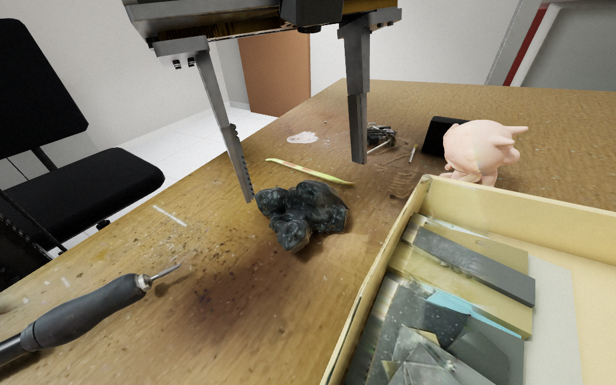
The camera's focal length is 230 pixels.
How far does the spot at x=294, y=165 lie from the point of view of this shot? 28.6 centimetres
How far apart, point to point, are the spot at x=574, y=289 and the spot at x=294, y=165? 24.3 centimetres
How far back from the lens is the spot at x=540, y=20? 77.2 centimetres
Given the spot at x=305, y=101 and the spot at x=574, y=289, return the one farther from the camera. The spot at x=305, y=101
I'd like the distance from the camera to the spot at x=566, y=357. 13.3 centimetres
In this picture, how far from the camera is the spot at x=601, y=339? 14.2 centimetres
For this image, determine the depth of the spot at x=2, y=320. 14.2 centimetres
